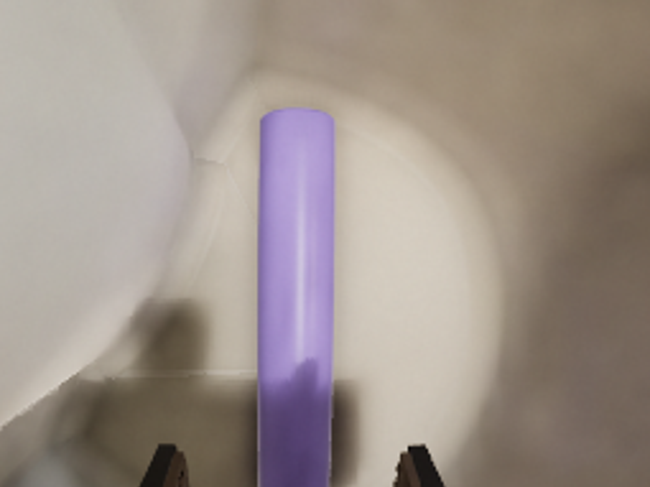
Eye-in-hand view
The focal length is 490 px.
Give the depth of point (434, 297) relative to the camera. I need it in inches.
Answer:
It's 8.5in away.
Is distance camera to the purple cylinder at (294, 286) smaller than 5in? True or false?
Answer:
False.
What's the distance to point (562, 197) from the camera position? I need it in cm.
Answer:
I'd say 17.0cm.
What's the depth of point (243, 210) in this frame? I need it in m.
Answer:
0.206m, roughly.
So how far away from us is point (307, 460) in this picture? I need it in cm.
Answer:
19.0cm, roughly.
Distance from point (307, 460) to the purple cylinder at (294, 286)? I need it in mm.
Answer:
Estimated: 74mm.
